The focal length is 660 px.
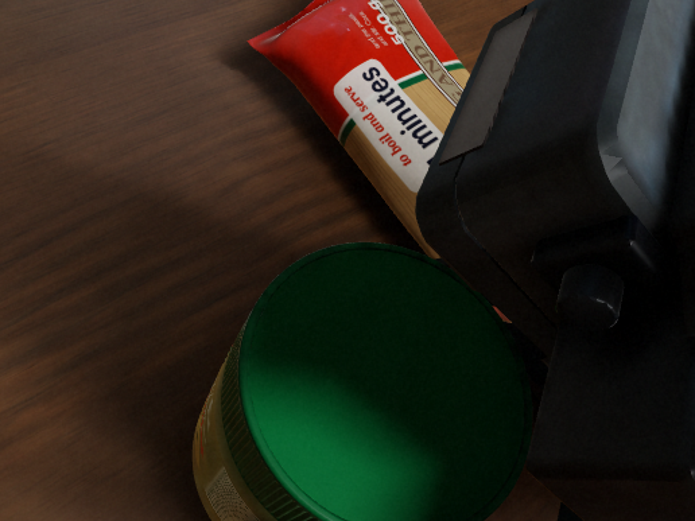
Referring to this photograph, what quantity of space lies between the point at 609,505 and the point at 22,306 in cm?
20.8

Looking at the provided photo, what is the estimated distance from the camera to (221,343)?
0.235m

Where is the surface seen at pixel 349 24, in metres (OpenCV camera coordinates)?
(0.000, -0.095, 0.272)

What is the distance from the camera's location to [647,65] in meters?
0.070

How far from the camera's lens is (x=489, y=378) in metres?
0.147

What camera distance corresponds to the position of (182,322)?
0.234 meters

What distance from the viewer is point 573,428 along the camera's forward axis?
0.205ft

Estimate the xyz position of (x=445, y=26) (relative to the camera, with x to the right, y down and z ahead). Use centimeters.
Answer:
(5.1, -12.4, 35.9)

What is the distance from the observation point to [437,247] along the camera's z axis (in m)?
0.077

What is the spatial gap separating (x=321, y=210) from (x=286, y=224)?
1.7 centimetres

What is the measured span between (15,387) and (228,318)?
0.075m

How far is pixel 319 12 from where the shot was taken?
275 millimetres

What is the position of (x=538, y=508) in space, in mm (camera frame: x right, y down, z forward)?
(69, 91, 243)

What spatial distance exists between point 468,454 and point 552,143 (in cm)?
8.8

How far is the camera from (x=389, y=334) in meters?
0.144

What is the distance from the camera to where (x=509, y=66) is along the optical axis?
0.082 metres
